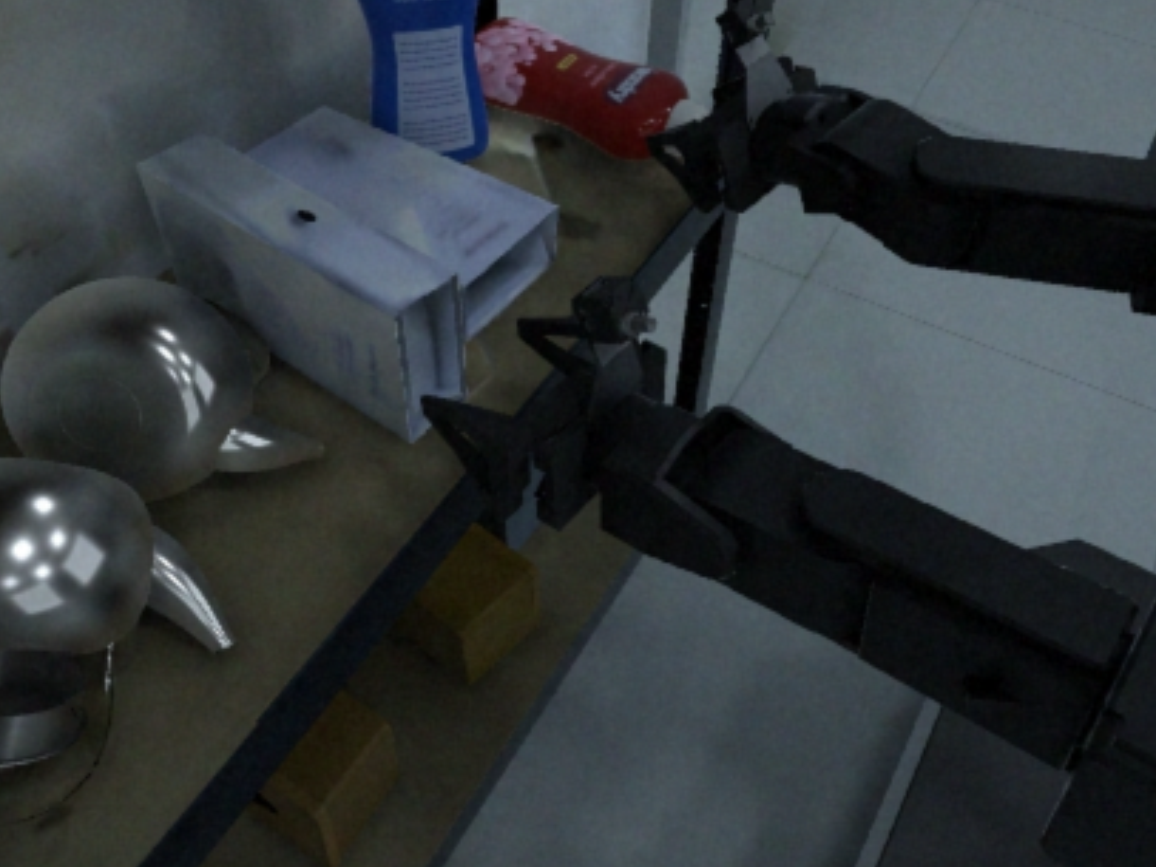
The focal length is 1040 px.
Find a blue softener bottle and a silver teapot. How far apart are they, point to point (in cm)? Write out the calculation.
Blue softener bottle: at (404, 9), depth ~ 74.6 cm
Silver teapot: at (129, 365), depth ~ 53.4 cm
Difference across the image ~ 27.8 cm
Depth difference = 74.6 - 53.4 = 21.2 cm
Total distance = sqrt(difference across the image**2 + depth difference**2) = sqrt(27.8**2 + 21.2**2) = 35.0 cm
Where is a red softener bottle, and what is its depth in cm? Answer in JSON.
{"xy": [595, 86], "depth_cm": 86.2}
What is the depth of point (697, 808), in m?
1.081
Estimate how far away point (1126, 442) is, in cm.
149.5
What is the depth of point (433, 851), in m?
0.874
